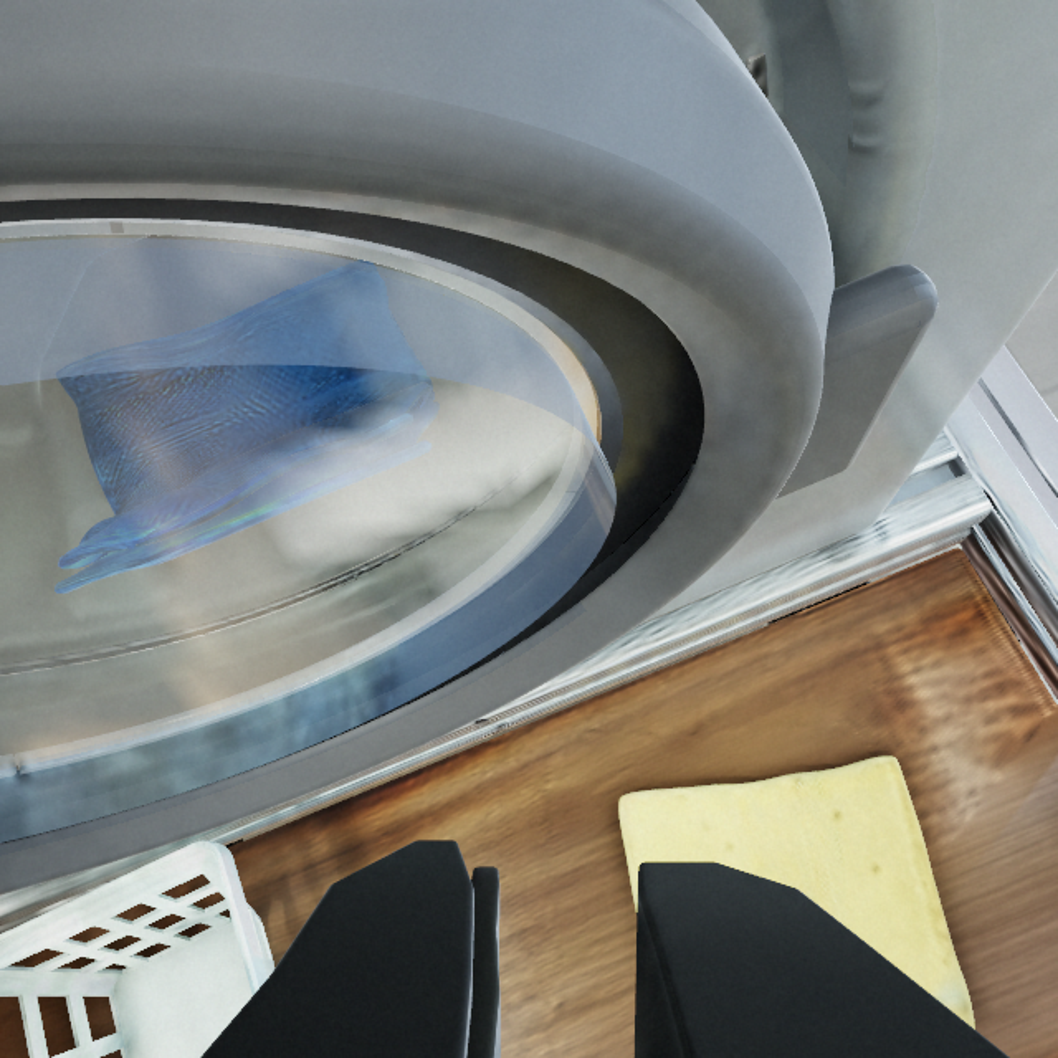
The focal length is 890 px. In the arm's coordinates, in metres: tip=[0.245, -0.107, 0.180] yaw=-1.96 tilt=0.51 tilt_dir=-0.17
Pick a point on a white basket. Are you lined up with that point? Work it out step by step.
White basket: pixel (212, 971)
Going straight down, the gripper lands at: (625, 869)
Gap right in the image ≈ -0.154 m
Gap up in the image ≈ -0.036 m
Image right, in the arm's axes = (cos(yaw), sin(yaw)) = (cos(-1.96), sin(-1.96)) = (-0.379, -0.925)
Image up, in the arm's axes = (-sin(yaw), cos(yaw)) = (0.925, -0.379)
Move = gap right · image right + gap up · image up = -0.154 · (-0.379, -0.925) + (-0.036) · (0.925, -0.379) = (0.025, 0.156) m
New position = tip + move = (0.245, -0.107) + (0.025, 0.156) = (0.270, 0.049) m
Distance to move = √(0.025² + 0.156²) = 0.158 m
Lined up (within 0.02 m)? 0.158 ≥ 0.02, so no
